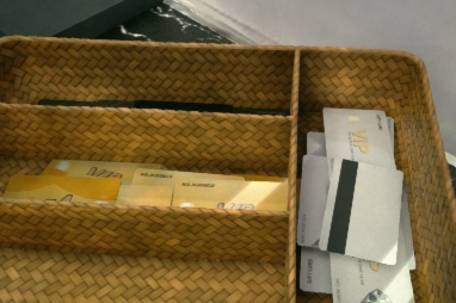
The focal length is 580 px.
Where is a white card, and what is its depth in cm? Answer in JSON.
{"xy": [369, 220], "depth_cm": 41.8}
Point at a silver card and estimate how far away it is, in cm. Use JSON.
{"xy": [309, 209], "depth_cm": 42.4}
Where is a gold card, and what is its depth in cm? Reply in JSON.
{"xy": [141, 175], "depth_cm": 44.8}
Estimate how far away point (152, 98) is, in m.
0.505
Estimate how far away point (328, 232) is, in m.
0.409
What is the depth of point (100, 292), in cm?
38.5
